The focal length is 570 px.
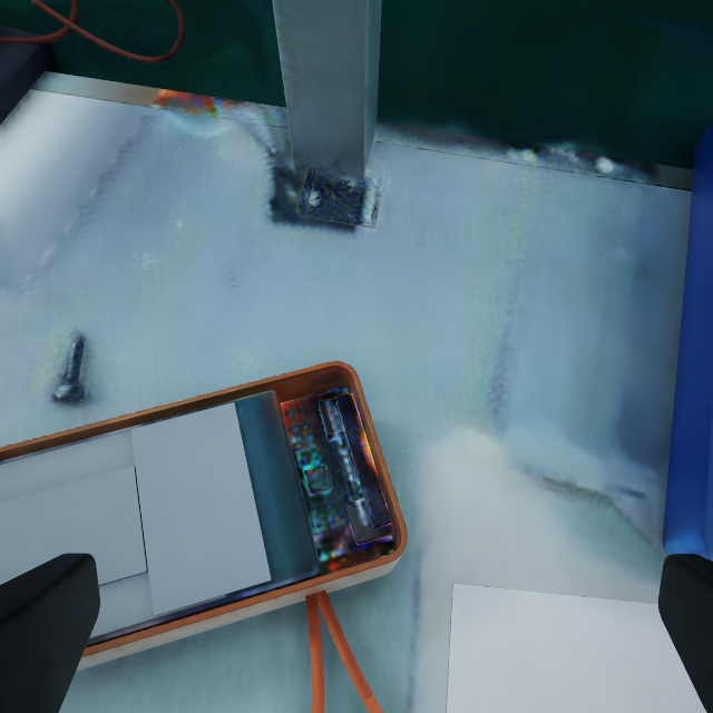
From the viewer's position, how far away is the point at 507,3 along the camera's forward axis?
352 mm

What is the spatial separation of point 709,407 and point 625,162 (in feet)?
0.493

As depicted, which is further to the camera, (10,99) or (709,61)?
(709,61)

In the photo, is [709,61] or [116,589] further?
[709,61]

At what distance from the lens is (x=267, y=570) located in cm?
16.3

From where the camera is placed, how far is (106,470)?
0.178m

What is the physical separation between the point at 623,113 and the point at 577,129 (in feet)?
0.099

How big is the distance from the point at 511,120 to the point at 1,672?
0.320m

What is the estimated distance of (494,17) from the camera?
347 millimetres

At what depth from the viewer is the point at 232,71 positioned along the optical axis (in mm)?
325

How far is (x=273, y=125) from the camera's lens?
0.304 metres

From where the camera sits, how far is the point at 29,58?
0.308 m

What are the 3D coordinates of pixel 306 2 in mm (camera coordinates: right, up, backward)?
(-18, 130, -207)

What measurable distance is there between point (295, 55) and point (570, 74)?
181 millimetres

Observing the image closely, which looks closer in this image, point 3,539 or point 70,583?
point 70,583

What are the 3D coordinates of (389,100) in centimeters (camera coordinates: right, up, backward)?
(1.8, 14.2, -31.5)

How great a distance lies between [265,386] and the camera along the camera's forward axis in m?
0.189

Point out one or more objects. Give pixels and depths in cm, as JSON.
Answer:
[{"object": "small screw", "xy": [69, 389], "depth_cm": 22.6}, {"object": "grey metal post", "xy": [337, 82], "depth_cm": 23.5}, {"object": "orange power bank case", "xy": [290, 418], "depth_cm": 20.0}]
